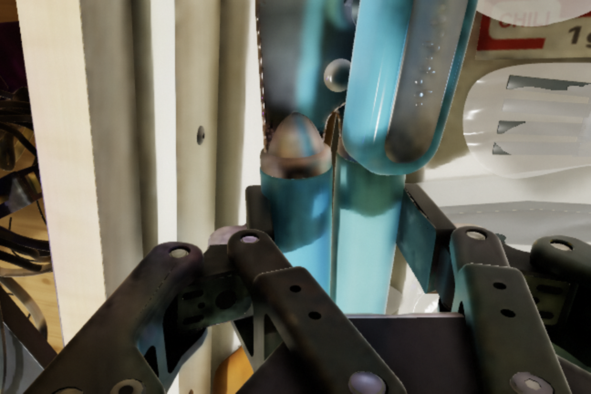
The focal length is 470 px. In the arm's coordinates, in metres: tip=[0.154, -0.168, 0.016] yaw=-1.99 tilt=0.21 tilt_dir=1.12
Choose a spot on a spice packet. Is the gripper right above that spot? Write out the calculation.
Spice packet: at (572, 35)
Spot straight below the gripper: (332, 167)
Offset right in the image ~ 0.080 m
Offset up in the image ~ 0.057 m
Image right, in the arm's axes = (cos(yaw), sin(yaw)) = (cos(-1.99), sin(-1.99)) = (-0.407, -0.913)
Image up, in the arm's axes = (-sin(yaw), cos(yaw)) = (0.913, -0.407)
Move = offset right * image right + offset up * image up = 0.080 * (-0.407, -0.913) + 0.057 * (0.913, -0.407) = (0.019, -0.096) m
New position = tip + move = (0.154, -0.168) + (0.019, -0.096) = (0.173, -0.264) m
Distance to move = sqrt(0.019**2 + (-0.096)**2) = 0.098 m
Lined up (within 0.02 m)? 0.098 >= 0.02, so no
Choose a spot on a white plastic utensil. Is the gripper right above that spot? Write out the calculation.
White plastic utensil: at (500, 110)
Spot straight below the gripper: (332, 167)
Offset right in the image ~ 0.061 m
Offset up in the image ~ 0.030 m
Image right, in the arm's axes = (cos(yaw), sin(yaw)) = (cos(-1.99), sin(-1.99)) = (-0.407, -0.913)
Image up, in the arm's axes = (-sin(yaw), cos(yaw)) = (0.913, -0.407)
Move = offset right * image right + offset up * image up = 0.061 * (-0.407, -0.913) + 0.030 * (0.913, -0.407) = (0.003, -0.068) m
New position = tip + move = (0.154, -0.168) + (0.003, -0.068) = (0.157, -0.236) m
Distance to move = sqrt(0.003**2 + (-0.068)**2) = 0.068 m
Lined up (within 0.02 m)? 0.068 >= 0.02, so no
